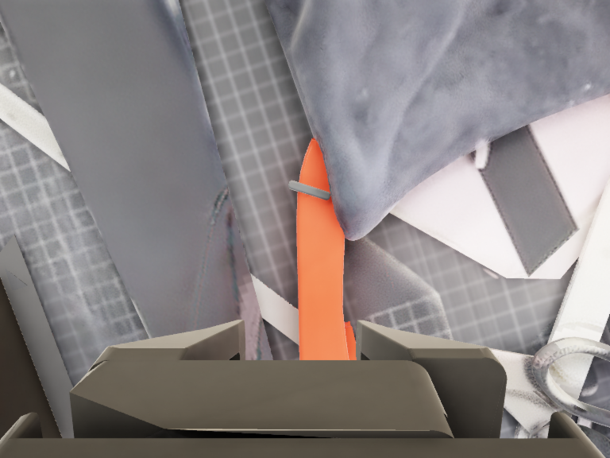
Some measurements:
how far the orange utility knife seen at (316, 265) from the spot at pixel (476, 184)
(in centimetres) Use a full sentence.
The real-world distance between the orange utility knife seen at (316, 265) and the spot at pixel (476, 184) is approximately 8.9 cm.

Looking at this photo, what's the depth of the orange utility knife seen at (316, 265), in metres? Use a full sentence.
Measured from the camera, the orange utility knife seen at (316, 265) is 0.226 m away.

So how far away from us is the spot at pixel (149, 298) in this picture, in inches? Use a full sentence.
The depth of the spot at pixel (149, 298) is 9.5 in.

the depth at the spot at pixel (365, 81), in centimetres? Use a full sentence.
The camera is separated from the spot at pixel (365, 81) by 20.0 cm.

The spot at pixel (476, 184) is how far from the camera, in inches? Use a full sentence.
The spot at pixel (476, 184) has a depth from the camera of 9.4 in.

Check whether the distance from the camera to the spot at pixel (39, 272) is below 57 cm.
Yes

